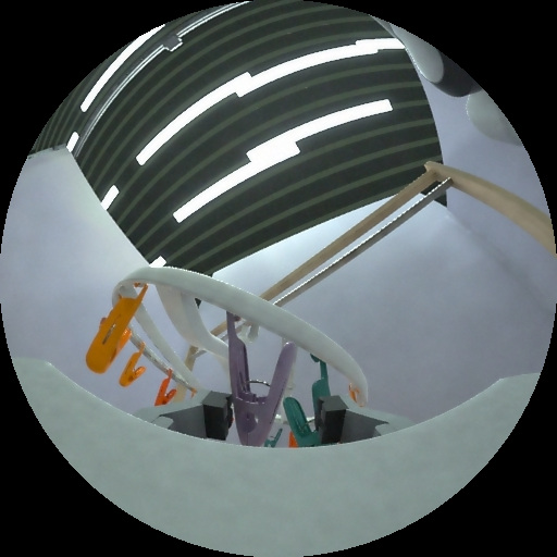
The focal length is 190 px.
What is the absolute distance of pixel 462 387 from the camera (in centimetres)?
20.1

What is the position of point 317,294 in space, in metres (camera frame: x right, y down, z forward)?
(0.122, 0.050, 0.599)

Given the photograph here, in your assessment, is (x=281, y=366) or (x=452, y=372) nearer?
(x=281, y=366)

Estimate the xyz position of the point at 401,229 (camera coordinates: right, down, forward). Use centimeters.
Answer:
(46.9, -18.8, 61.1)

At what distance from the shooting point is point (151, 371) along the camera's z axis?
0.514m

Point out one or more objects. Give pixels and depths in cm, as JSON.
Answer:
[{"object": "white oval hanger", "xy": [294, 336], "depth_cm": 9.9}, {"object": "wooden stand", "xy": [331, 250], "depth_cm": 24.4}]

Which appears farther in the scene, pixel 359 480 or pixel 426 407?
pixel 426 407

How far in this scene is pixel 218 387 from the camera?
1.629 feet

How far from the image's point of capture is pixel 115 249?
0.545 metres

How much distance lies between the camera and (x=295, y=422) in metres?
0.095

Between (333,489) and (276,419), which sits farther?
(276,419)

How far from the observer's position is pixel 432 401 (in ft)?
0.736

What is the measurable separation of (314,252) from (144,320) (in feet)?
2.272

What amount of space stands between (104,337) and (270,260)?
33.13 inches

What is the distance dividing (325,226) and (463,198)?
0.640 m

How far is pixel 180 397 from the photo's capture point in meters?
0.322

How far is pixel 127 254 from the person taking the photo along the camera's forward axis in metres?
0.598

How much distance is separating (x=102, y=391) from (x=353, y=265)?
0.886 metres
